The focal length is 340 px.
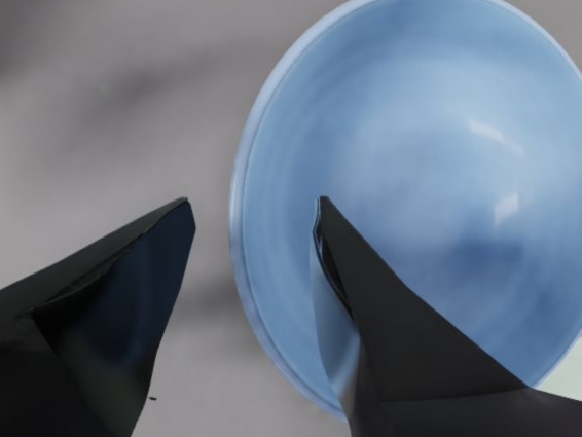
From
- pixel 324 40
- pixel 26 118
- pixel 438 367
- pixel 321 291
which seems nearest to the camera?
pixel 438 367

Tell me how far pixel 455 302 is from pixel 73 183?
0.163 m

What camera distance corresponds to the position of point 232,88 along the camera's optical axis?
0.124 metres

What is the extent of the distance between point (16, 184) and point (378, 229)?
156 millimetres

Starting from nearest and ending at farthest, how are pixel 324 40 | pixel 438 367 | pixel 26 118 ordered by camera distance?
1. pixel 438 367
2. pixel 324 40
3. pixel 26 118

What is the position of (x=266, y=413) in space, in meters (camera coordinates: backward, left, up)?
(-0.136, 0.012, -0.087)

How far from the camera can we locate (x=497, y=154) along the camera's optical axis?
0.124 m

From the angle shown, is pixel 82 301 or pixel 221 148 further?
pixel 221 148

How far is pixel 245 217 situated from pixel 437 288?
3.73 inches

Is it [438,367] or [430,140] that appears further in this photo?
[430,140]

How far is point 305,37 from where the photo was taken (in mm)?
69

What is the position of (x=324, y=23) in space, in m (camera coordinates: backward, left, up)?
(-0.069, -0.007, 0.045)

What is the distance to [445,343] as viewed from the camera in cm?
3.3

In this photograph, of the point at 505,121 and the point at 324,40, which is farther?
the point at 505,121

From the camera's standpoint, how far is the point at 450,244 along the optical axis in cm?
13.4

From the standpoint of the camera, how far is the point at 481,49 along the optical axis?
0.096 metres

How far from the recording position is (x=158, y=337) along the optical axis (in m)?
0.066

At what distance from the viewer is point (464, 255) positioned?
13.3cm

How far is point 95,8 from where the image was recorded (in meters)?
0.113

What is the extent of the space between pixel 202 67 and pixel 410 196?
9.7cm

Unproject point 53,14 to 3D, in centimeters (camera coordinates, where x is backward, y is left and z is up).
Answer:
(-11.1, 11.2, 8.8)

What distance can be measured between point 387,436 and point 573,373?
234 millimetres

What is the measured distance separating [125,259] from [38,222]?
0.103 m
